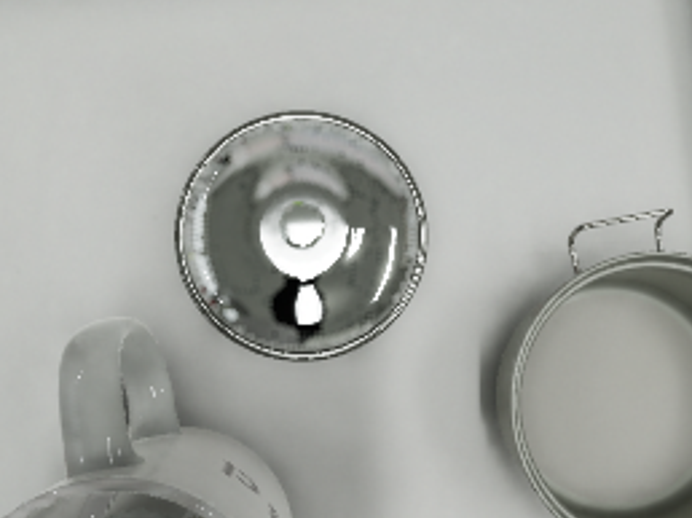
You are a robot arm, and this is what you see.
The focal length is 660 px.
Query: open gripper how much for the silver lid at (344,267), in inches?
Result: About 3.7 inches across.
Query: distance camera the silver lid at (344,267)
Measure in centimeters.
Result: Estimated at 24.0 centimeters.
